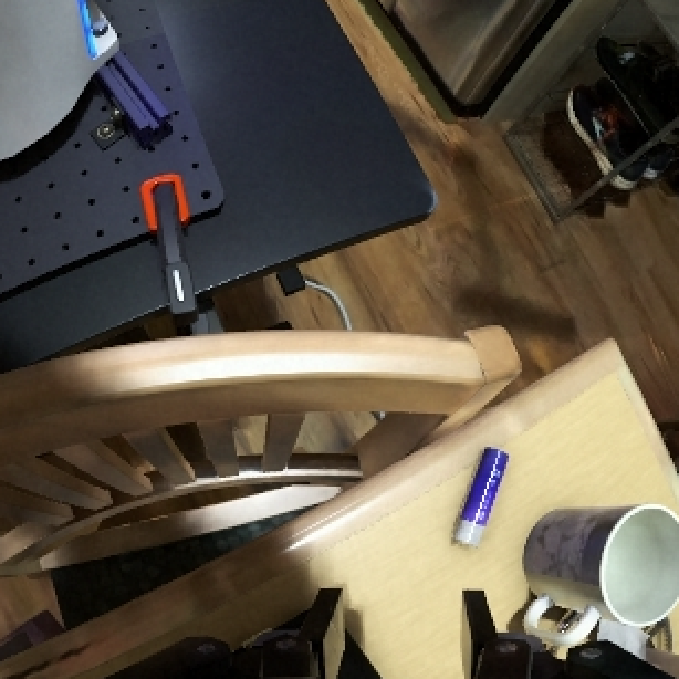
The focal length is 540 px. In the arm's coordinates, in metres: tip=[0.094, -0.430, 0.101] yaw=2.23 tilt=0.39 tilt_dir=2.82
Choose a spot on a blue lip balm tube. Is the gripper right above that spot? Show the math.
Blue lip balm tube: at (489, 465)
Spot straight below the gripper: (314, 552)
Error right in the image ~ 0.113 m
Error up in the image ~ 0.056 m
Image right, in the arm's axes = (cos(yaw), sin(yaw)) = (cos(2.23), sin(2.23)) = (-0.612, 0.790)
Image up, in the arm's axes = (-sin(yaw), cos(yaw)) = (-0.790, -0.612)
Move = error right * image right + error up * image up = 0.113 * (-0.612, 0.790) + 0.056 * (-0.790, -0.612) = (-0.113, 0.055) m
Goal = tip + move = (0.094, -0.430) + (-0.113, 0.055) = (-0.019, -0.375) m
Distance to move = sqrt((-0.113)**2 + 0.055**2) = 0.126 m
Lined up (within 0.02 m)? 0.126 >= 0.02, so no
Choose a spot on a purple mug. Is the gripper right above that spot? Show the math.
Purple mug: at (651, 556)
Spot straight below the gripper: (314, 552)
Error right in the image ~ 0.219 m
Error up in the image ~ -0.011 m
Image right, in the arm's axes = (cos(yaw), sin(yaw)) = (cos(2.23), sin(2.23)) = (-0.612, 0.790)
Image up, in the arm's axes = (-sin(yaw), cos(yaw)) = (-0.790, -0.612)
Move = error right * image right + error up * image up = 0.219 * (-0.612, 0.790) + (-0.011) * (-0.790, -0.612) = (-0.125, 0.180) m
Goal = tip + move = (0.094, -0.430) + (-0.125, 0.180) = (-0.031, -0.250) m
Distance to move = sqrt((-0.125)**2 + 0.180**2) = 0.219 m
Lined up (within 0.02 m)? 0.219 >= 0.02, so no
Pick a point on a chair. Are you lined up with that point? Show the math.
Chair: at (372, 366)
Spot straight below the gripper: (314, 552)
Error right in the image ~ 0.010 m
Error up in the image ~ 0.100 m
Image right, in the arm's axes = (cos(yaw), sin(yaw)) = (cos(2.23), sin(2.23)) = (-0.612, 0.790)
Image up, in the arm's axes = (-sin(yaw), cos(yaw)) = (-0.790, -0.612)
Move = error right * image right + error up * image up = 0.010 * (-0.612, 0.790) + 0.100 * (-0.790, -0.612) = (-0.085, -0.053) m
Goal = tip + move = (0.094, -0.430) + (-0.085, -0.053) = (0.009, -0.483) m
Distance to move = sqrt((-0.085)**2 + (-0.053)**2) = 0.100 m
Lined up (within 0.02 m)? 0.100 >= 0.02, so no
